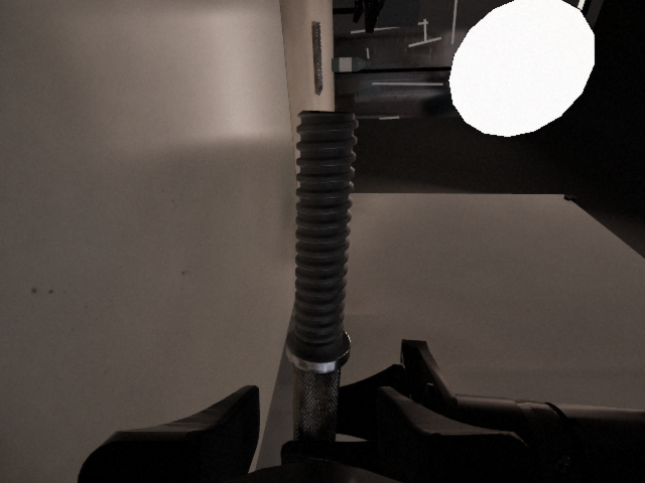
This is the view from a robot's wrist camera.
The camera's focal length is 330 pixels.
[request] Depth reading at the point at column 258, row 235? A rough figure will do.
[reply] 57 cm.
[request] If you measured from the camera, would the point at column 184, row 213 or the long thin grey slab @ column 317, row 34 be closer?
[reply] The point at column 184, row 213.
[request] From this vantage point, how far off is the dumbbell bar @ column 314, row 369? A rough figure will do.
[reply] 16 cm.
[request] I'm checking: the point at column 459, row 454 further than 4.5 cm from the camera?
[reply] Yes.
